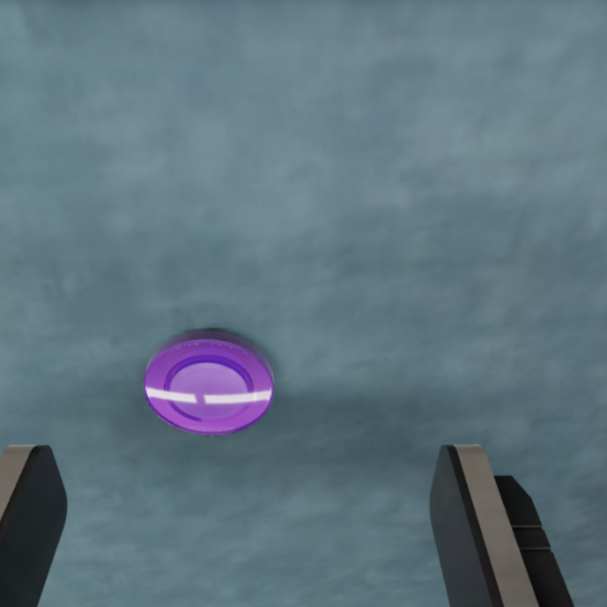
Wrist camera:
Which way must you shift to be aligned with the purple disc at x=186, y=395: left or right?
left
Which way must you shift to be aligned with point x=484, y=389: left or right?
right
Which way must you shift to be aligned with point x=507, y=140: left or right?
right
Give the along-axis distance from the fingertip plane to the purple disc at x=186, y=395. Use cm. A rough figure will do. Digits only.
2
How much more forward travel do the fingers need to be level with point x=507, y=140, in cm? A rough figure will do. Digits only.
3
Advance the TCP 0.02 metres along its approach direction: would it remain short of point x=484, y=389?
Yes
